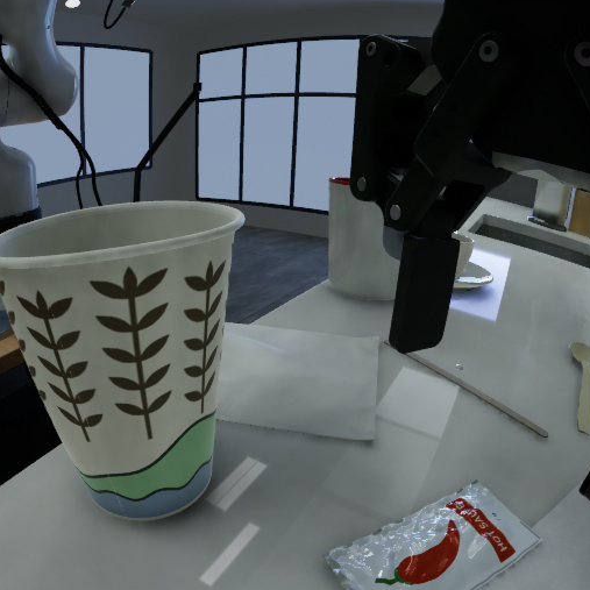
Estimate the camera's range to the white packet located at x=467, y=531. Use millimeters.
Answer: Estimated at 139 millimetres.
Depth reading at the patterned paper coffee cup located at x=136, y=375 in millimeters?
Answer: Maybe 112 millimetres.
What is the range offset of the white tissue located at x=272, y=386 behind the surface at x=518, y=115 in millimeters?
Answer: Approximately 157 millimetres.
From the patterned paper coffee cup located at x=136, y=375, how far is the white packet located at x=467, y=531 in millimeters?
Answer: Just about 139 millimetres.
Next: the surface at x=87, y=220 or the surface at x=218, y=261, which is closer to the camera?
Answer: the surface at x=218, y=261
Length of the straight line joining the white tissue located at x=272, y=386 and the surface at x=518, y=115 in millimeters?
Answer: About 197 millimetres apart.
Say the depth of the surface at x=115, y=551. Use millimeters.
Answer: Approximately 126 millimetres.
